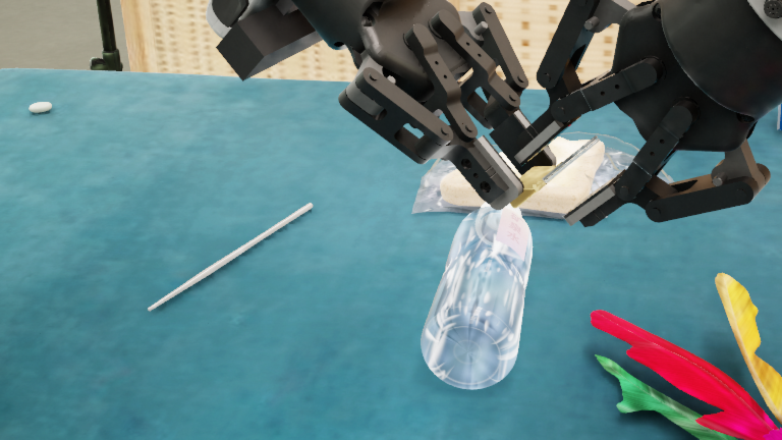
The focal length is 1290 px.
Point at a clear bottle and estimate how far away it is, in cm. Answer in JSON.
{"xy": [488, 342], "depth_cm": 73.7}
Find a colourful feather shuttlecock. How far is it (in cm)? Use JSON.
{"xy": [706, 384], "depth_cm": 71.7}
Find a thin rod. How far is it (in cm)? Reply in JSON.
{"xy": [191, 282], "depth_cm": 88.6}
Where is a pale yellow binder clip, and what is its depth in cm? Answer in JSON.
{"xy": [546, 174], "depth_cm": 70.6}
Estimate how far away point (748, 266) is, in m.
0.874
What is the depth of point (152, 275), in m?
0.906
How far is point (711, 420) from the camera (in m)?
0.692
